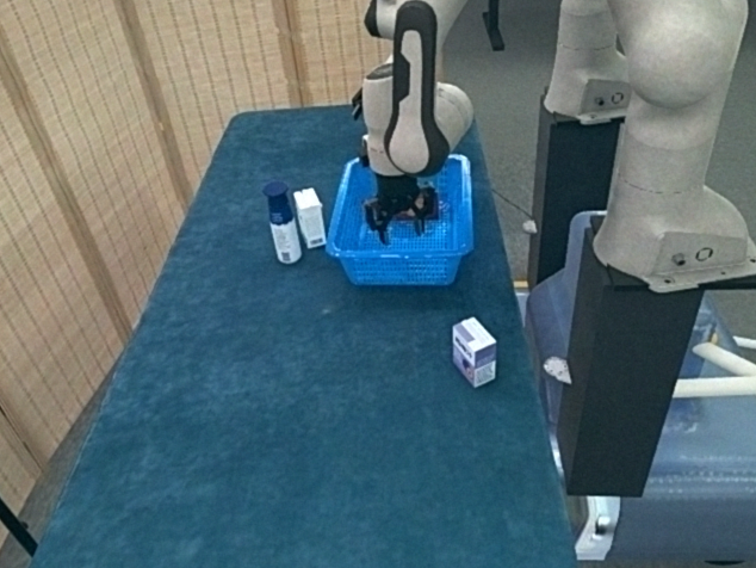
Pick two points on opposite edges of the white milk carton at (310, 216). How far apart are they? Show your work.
True size ≈ 12.0 cm
Edges: (305, 189), (317, 245)
Size in the image = √((317 − 305)² + (245 − 189)²) = 57 px
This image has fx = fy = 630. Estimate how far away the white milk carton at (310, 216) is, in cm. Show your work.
Distance = focal length × true size ÷ size in the image = 630 × 12.0 ÷ 57 = 132.6 cm
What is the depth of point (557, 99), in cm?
131.7
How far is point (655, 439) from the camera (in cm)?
112.4
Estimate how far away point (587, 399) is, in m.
1.075
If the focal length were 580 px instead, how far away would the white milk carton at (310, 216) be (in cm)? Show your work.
Distance = focal length × true size ÷ size in the image = 580 × 12.0 ÷ 57 = 122.1 cm
